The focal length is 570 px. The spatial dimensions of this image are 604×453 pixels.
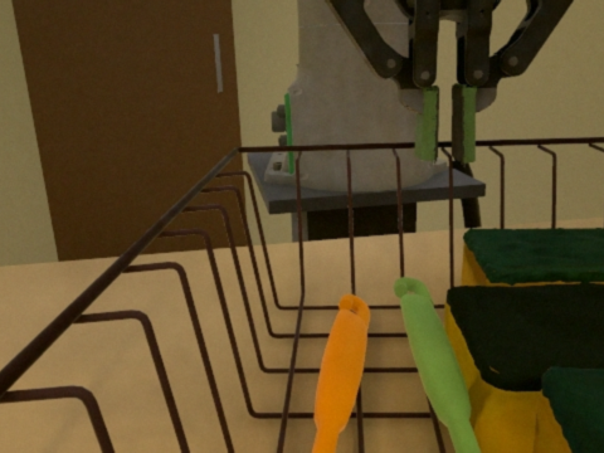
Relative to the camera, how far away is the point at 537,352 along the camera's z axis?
7.12 inches

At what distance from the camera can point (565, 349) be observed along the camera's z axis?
18.2cm

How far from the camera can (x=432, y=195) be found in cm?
50.4

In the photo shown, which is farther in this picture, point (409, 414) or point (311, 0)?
point (311, 0)

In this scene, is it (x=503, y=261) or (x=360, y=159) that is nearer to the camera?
(x=503, y=261)

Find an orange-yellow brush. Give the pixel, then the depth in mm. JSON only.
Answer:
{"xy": [351, 346], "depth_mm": 227}

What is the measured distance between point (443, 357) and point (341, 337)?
1.80 inches

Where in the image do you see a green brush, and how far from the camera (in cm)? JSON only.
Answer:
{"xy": [444, 363], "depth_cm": 19.6}

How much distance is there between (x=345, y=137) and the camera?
49.8cm

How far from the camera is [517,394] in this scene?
169 millimetres

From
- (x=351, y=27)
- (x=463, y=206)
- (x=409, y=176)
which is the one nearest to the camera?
(x=351, y=27)

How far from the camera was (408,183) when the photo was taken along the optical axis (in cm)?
51.0

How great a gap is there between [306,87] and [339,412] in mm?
375

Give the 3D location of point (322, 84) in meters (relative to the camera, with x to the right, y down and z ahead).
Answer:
(0.018, -0.125, 0.498)

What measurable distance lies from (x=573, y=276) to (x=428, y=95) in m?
0.12

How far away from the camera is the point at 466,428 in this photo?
0.16 metres

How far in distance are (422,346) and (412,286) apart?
0.07 m

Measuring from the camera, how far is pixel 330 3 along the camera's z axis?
28.7cm

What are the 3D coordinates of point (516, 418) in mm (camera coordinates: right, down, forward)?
(66, 59, 171)
